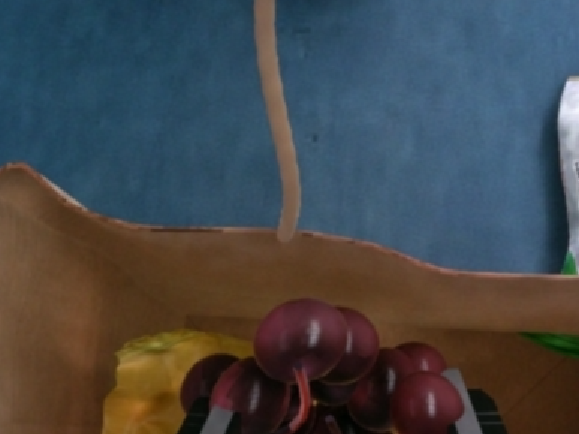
- Depth of the surface at (299, 368) from the viewer?
- around 0.149 metres
- Distance from the surface at (551, 353) to the surface at (446, 90)?
- around 0.152 metres
- How far back from the lens is the dark red grapes near (376, 403)?
- around 0.196 metres
- Less than 0.2 metres from the camera: is that where the surface at (551, 353) is?
- no
- Depth comparison between the surface at (446, 90) and the surface at (18, 202): which is farther?
- the surface at (446, 90)
- How distant is the surface at (299, 368) from the dark red grapes near (376, 403)?
- around 0.053 metres
